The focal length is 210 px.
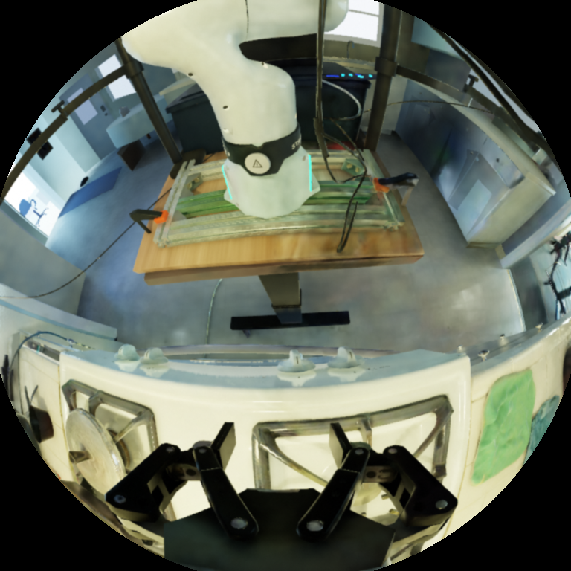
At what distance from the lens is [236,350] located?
0.40 metres

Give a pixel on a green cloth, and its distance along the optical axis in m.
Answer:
(494, 387), 0.169 m

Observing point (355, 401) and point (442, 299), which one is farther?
point (442, 299)

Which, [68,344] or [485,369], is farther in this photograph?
[68,344]

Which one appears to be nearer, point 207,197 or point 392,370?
point 392,370

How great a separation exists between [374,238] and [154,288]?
1.49m

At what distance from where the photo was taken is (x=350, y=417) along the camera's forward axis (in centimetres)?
19.5

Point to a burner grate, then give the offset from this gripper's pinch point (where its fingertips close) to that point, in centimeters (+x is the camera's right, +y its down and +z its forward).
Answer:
(262, 473), offset (-2.5, 11.4, 4.0)

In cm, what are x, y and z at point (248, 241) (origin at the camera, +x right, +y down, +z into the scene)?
(-6.9, -8.3, 37.4)

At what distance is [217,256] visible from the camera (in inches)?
14.46

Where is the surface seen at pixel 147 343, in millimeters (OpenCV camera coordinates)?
(-952, 403, 1161)

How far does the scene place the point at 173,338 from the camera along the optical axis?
1167 millimetres

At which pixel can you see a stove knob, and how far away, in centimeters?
(295, 359), 26.7 centimeters

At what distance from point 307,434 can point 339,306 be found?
102.5cm

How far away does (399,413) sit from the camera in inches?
7.34

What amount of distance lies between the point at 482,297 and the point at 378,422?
5.600ft

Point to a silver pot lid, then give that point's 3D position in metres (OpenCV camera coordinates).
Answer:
(99,424), at (-0.270, 0.202, 0.159)

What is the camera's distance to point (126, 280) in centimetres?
136.6

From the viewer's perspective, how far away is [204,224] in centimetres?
35.3

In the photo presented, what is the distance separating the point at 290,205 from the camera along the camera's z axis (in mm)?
333

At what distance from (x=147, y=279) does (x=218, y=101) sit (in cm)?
37.8
